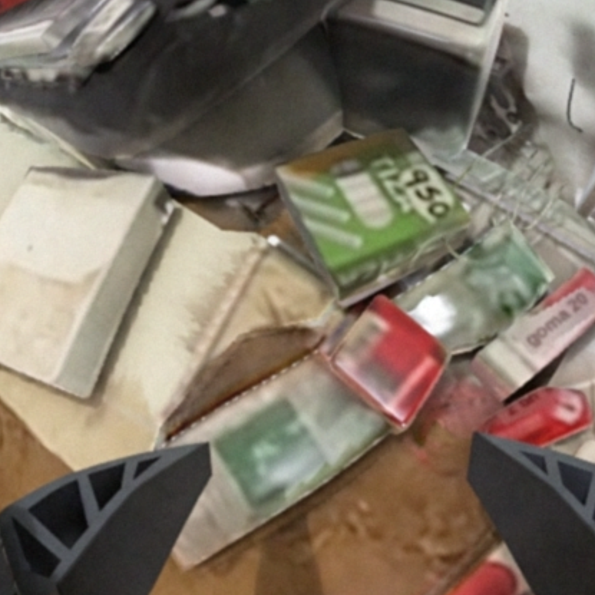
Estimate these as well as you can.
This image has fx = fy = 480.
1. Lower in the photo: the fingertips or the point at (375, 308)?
The fingertips
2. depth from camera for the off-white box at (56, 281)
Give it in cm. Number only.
19.1
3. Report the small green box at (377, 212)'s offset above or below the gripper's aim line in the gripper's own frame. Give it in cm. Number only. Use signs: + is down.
-6.5
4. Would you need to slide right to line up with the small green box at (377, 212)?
Yep
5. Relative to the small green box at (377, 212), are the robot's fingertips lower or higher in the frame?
Lower
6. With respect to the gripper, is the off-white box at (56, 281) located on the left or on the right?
left
